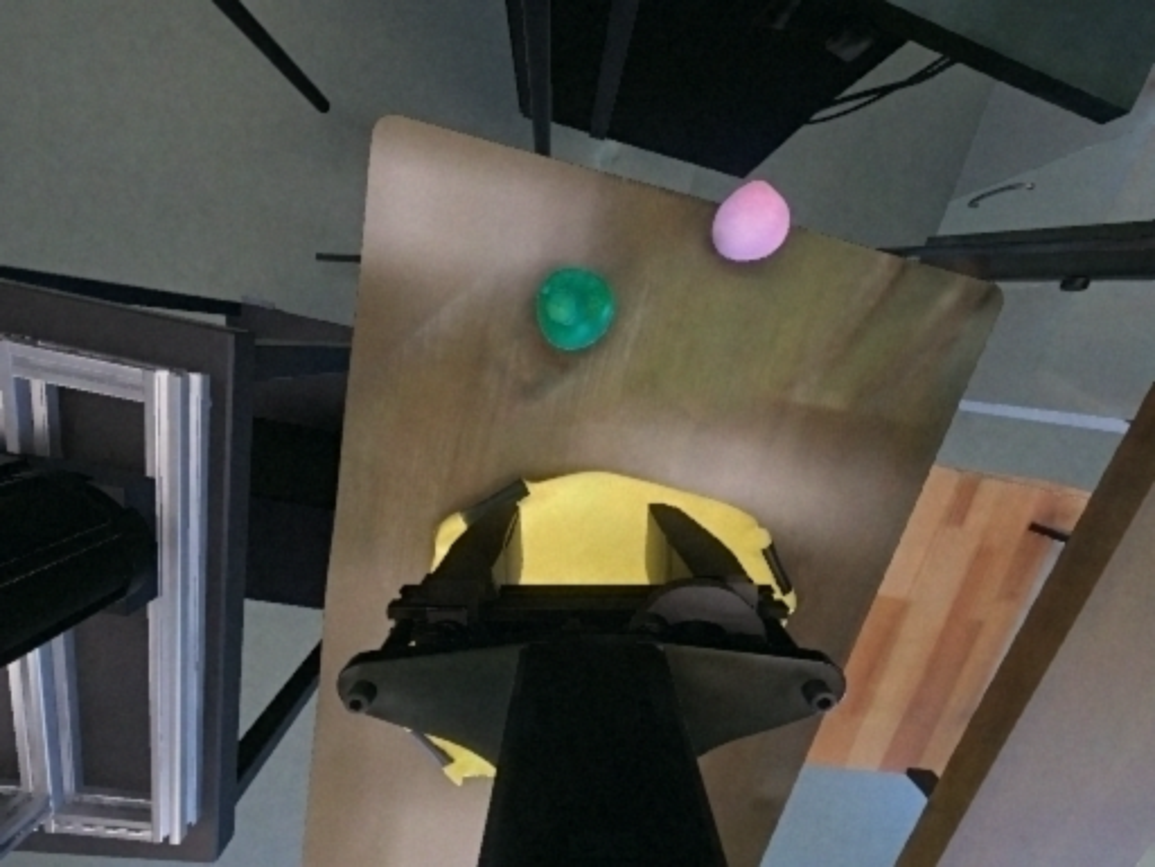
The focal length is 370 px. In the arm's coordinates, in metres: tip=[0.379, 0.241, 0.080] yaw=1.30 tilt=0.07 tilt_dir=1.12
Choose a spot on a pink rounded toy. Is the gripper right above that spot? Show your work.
Pink rounded toy: at (745, 224)
Going straight down, the gripper lands at: (569, 444)
Offset right in the picture ~ 0.098 m
Offset up in the picture ~ 0.135 m
Picture right, in the arm's axes = (cos(yaw), sin(yaw)) = (cos(1.30), sin(1.30)) = (0.267, 0.964)
Picture up, in the arm's axes = (-sin(yaw), cos(yaw)) = (-0.964, 0.267)
Move = offset right * picture right + offset up * picture up = 0.098 * (0.267, 0.964) + 0.135 * (-0.964, 0.267) = (-0.104, 0.131) m
Target = tip + move = (0.379, 0.241) + (-0.104, 0.131) = (0.275, 0.372) m
Distance to move = sqrt((-0.104)**2 + 0.131**2) = 0.167 m
Lined up (within 0.02 m)? 0.167 >= 0.02, so no
